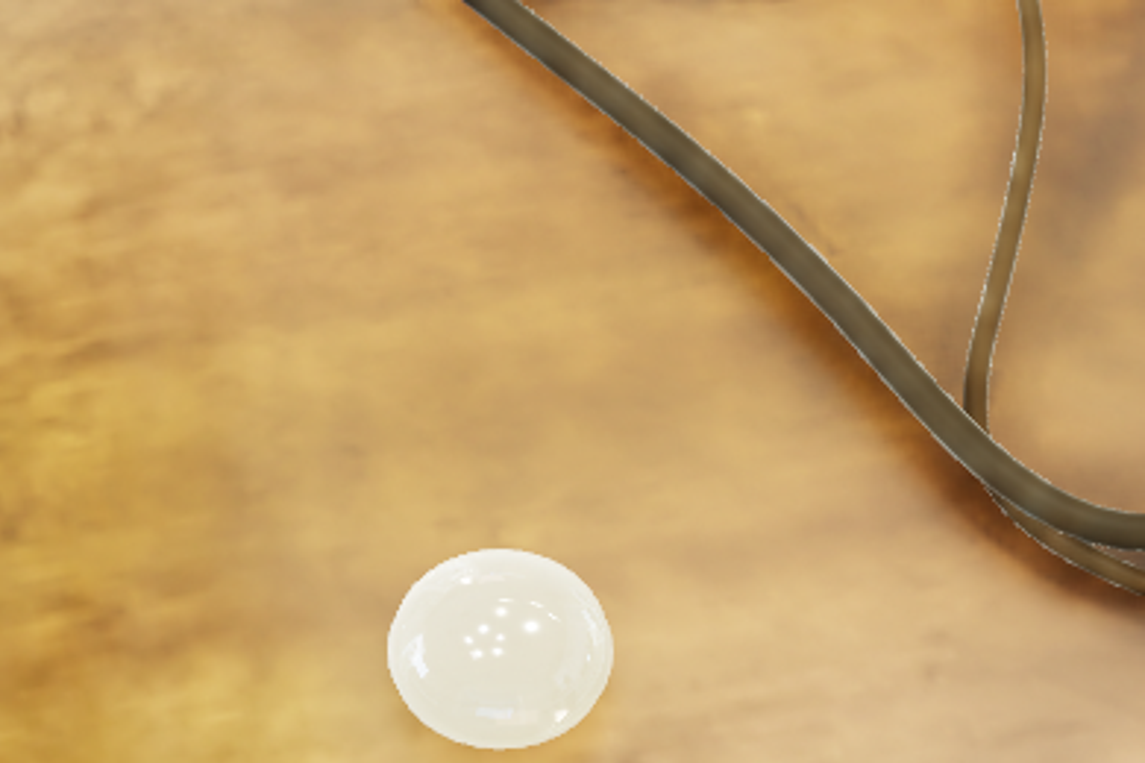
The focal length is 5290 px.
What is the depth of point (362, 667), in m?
0.515
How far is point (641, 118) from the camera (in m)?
0.550
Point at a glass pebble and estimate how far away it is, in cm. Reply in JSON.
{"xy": [532, 650], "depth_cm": 50.3}
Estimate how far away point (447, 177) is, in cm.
55.3
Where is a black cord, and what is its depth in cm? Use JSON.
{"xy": [529, 30], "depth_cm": 55.9}
